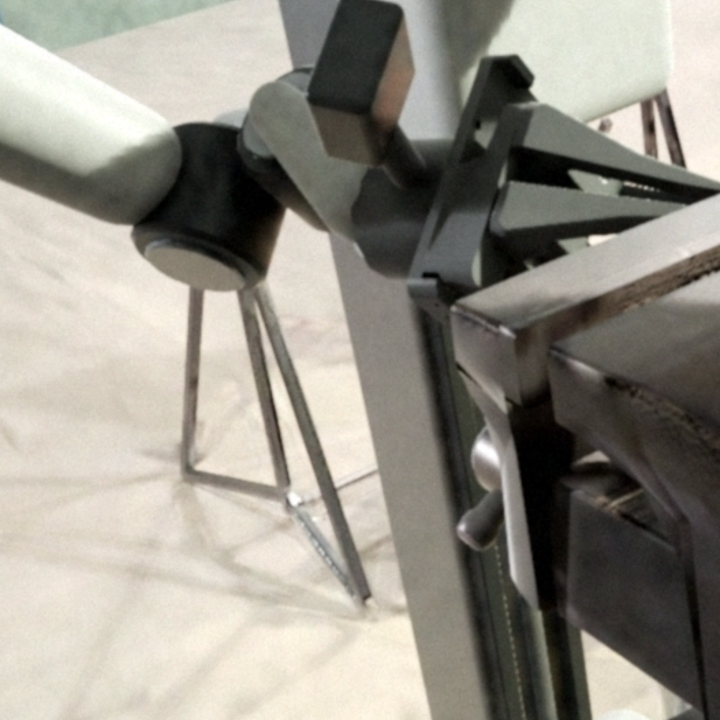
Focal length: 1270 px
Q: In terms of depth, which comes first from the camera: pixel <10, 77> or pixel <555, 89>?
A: pixel <10, 77>
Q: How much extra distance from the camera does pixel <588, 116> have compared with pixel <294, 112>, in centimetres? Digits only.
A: 18.9
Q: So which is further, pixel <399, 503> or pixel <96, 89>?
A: pixel <399, 503>
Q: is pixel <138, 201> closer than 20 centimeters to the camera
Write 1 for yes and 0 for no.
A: 0
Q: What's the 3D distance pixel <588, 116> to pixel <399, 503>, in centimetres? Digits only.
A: 37.3
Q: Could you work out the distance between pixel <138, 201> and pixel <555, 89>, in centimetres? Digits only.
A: 25.3
